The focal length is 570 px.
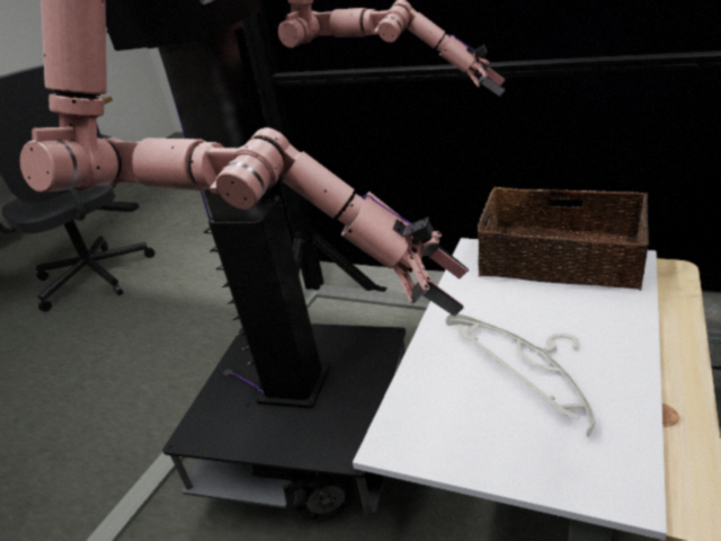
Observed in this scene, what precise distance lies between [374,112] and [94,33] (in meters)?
1.713

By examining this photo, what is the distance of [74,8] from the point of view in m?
0.694

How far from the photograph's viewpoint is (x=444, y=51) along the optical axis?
1452 mm

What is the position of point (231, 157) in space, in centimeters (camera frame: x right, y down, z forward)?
(-16.2, -14.2, 72.1)

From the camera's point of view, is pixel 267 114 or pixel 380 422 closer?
pixel 380 422

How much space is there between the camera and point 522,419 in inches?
41.22

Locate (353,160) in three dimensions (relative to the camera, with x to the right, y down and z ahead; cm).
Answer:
(-3.2, -47.7, 248.7)

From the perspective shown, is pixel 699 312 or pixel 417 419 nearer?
pixel 417 419

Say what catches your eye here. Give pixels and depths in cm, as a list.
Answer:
- brown wicker basket (578, 264): 132.9 cm
- plastic clothes hanger (465, 321): 128.5 cm

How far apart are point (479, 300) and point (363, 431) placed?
18.11 inches

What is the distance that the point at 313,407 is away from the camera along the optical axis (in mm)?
1589

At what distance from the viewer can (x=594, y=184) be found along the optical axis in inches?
85.99

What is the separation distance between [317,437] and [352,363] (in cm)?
28.8

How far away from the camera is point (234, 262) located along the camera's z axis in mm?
1383

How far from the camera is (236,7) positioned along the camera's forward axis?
3.765 ft

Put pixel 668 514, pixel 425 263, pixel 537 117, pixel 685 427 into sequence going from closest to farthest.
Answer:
pixel 668 514 → pixel 685 427 → pixel 537 117 → pixel 425 263

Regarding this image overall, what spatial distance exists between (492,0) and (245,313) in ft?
4.573

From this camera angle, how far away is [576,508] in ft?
2.906
